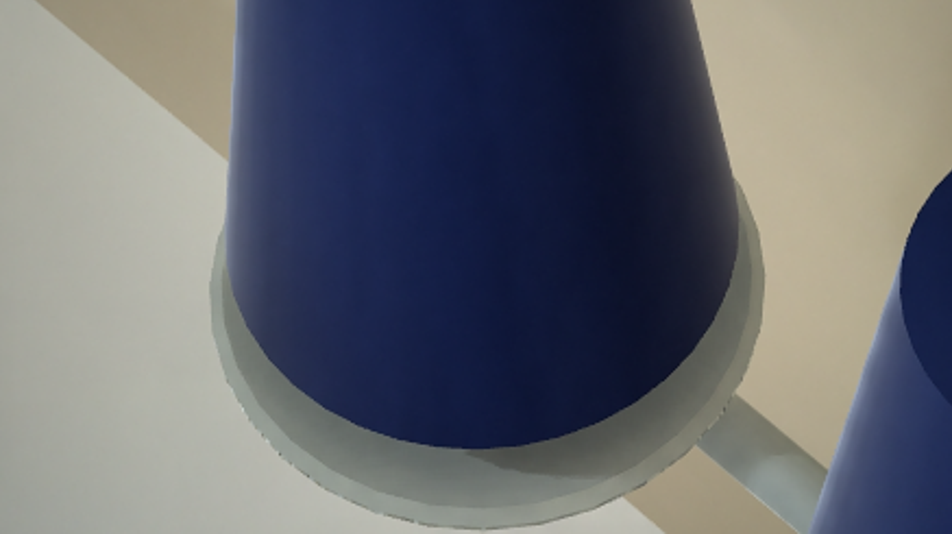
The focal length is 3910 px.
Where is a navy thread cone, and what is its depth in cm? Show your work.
Pixel: (445, 240)
Endpoints: (226, 177), (734, 177)
Size in pixels = 734 - 226 = 508 px
True size ≈ 7.2 cm
Depth = focal length * true size / size in pixels = 3910 * 7.2 / 508 = 55.4 cm
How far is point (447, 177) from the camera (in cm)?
51.1
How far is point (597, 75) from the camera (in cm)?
50.6
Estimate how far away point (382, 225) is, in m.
0.521
